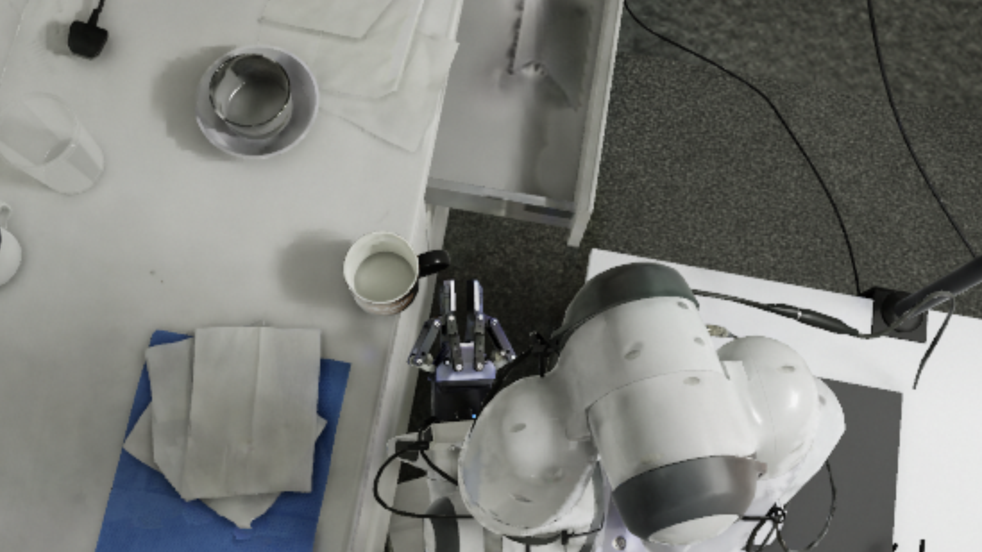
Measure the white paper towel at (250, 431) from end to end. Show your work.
Real size ≈ 20.1 cm
Endpoints: (247, 494), (256, 327)
Apparent size = √((256 − 247)² + (494 − 327)²) = 167 px
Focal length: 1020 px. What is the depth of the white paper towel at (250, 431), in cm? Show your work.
Distance = focal length × real size ÷ apparent size = 1020 × 20.1 ÷ 167 = 122.8 cm
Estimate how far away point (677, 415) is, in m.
0.729
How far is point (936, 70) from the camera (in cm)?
244.6
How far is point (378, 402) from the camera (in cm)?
127.4
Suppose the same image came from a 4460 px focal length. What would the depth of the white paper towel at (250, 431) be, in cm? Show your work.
Distance = focal length × real size ÷ apparent size = 4460 × 20.1 ÷ 167 = 536.8 cm
